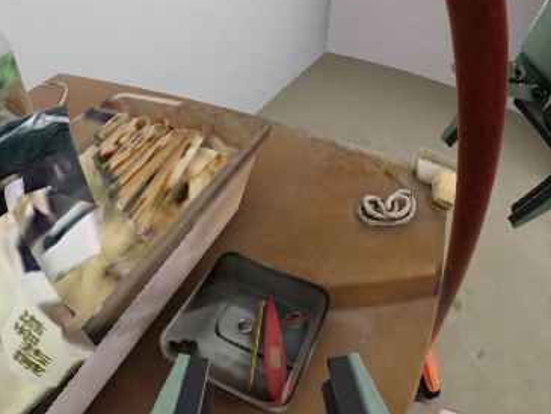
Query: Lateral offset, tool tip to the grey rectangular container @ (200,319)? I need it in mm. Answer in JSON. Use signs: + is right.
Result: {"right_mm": -45}
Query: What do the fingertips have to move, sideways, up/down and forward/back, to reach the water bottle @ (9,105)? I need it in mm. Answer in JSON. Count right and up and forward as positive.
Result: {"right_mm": -318, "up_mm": 135, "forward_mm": 182}
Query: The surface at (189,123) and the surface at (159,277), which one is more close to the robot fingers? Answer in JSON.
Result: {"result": "surface at (159,277)"}
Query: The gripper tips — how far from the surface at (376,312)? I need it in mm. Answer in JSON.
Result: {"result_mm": 132}
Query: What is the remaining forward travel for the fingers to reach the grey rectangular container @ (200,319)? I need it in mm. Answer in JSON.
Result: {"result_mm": 75}
